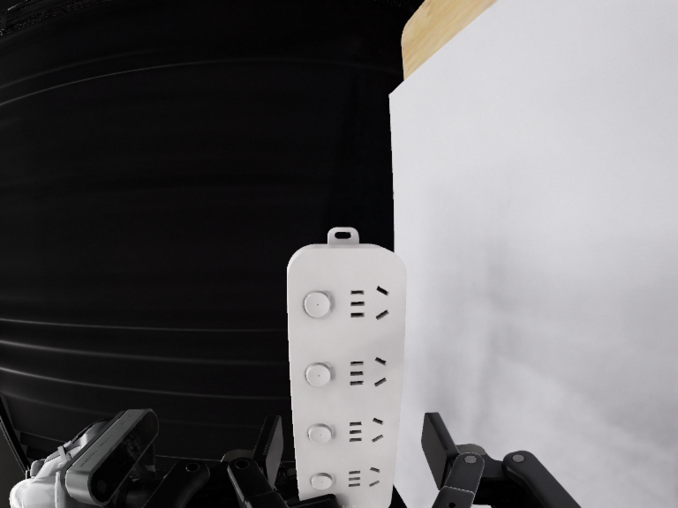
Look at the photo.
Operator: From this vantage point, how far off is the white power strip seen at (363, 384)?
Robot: 7.0 inches
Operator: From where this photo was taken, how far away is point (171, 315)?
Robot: 48.2 inches
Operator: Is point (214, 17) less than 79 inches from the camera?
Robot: yes
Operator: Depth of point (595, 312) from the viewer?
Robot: 4.6 inches
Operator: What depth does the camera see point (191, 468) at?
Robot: 3.5 inches
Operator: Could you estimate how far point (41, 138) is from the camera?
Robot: 37.0 inches
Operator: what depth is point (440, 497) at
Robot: 3.0 inches
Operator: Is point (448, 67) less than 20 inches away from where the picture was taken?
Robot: yes
